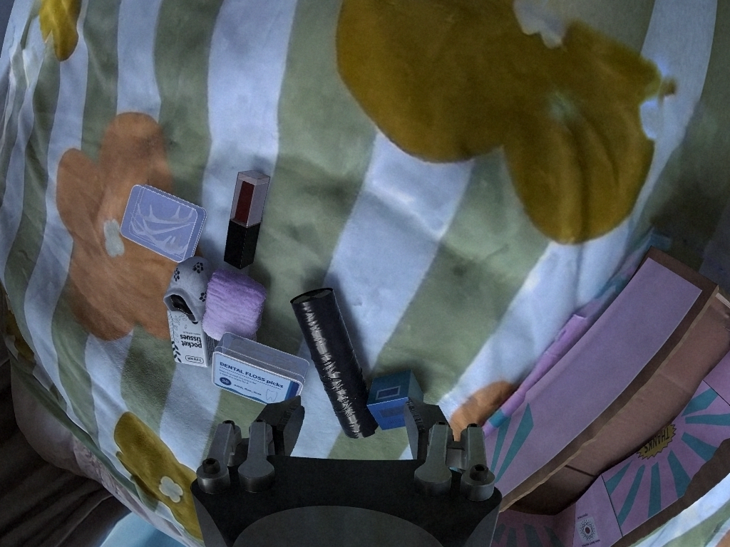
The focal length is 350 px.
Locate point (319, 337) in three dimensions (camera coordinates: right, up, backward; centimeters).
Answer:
(-3.7, -5.3, -27.9)

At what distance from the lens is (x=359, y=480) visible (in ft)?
0.311

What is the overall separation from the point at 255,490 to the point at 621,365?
7.93 inches

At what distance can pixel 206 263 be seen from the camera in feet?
0.992

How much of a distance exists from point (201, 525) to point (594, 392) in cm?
21.9

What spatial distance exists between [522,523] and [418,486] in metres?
0.346

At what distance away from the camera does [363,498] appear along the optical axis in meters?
0.085

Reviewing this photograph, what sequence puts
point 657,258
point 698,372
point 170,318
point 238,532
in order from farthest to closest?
point 170,318
point 698,372
point 657,258
point 238,532

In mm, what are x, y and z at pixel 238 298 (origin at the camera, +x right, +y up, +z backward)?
(-110, -21, -289)

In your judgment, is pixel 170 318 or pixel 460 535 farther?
pixel 170 318

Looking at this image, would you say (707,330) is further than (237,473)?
Yes

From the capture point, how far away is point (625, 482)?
23.5 cm

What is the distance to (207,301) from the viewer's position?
0.971 feet

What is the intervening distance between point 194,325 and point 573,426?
13.58 inches

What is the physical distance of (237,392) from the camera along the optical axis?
0.315 meters

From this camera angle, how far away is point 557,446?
0.185 m

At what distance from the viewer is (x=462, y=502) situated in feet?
0.265
